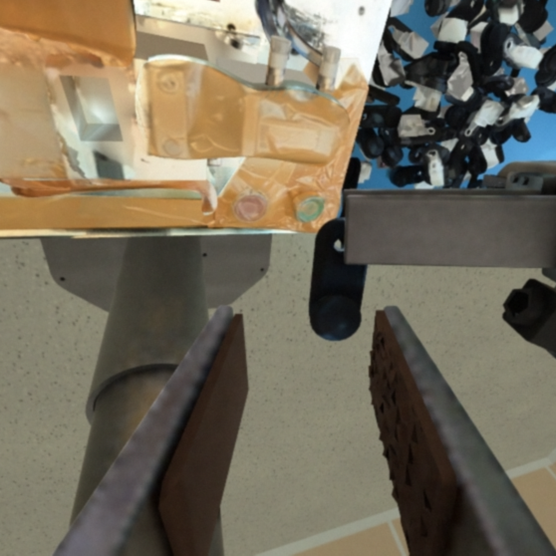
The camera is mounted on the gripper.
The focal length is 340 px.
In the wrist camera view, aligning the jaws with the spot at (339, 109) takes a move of 0.015 metres to the right and 0.068 metres up.
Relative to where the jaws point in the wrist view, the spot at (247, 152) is 0.047 metres up.
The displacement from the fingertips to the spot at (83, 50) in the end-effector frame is 0.090 metres to the left, 0.087 metres up and 0.080 metres forward.
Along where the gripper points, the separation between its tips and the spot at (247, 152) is 0.106 metres.
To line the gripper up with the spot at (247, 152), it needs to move 0.032 metres to the left.
